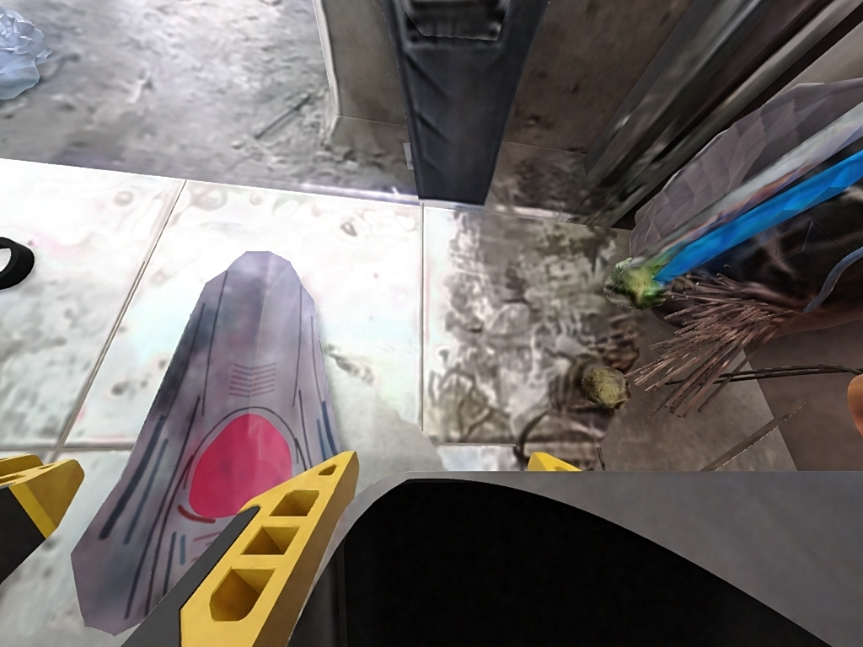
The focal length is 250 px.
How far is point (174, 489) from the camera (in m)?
0.228
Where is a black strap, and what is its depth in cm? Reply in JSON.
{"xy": [18, 264], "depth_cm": 33.0}
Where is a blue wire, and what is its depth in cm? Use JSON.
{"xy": [821, 296], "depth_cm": 25.8}
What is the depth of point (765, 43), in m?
0.352
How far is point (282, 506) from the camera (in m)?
0.081
